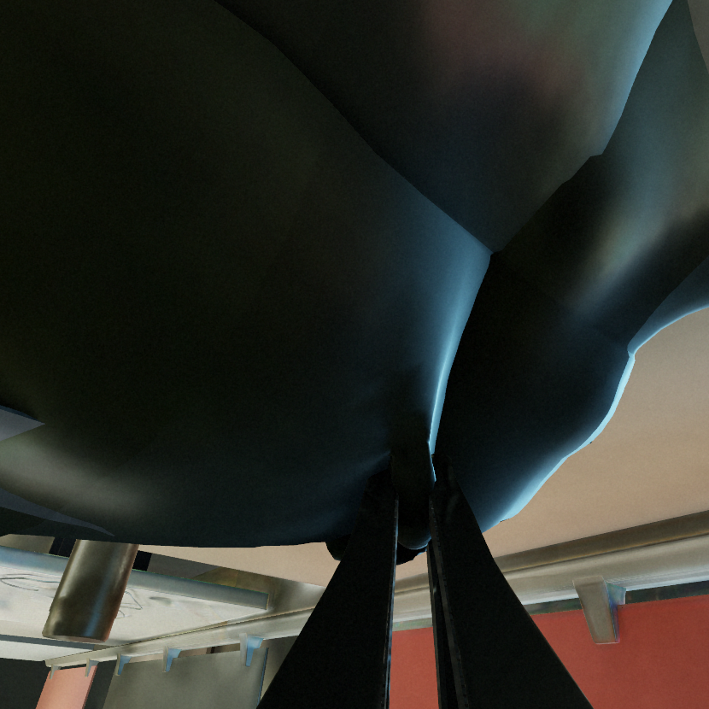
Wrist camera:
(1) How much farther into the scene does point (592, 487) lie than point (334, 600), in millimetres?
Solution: 504 mm more distance.
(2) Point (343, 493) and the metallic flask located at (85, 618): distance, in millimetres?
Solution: About 677 mm.
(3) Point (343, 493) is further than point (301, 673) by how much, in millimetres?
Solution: That's about 38 mm.
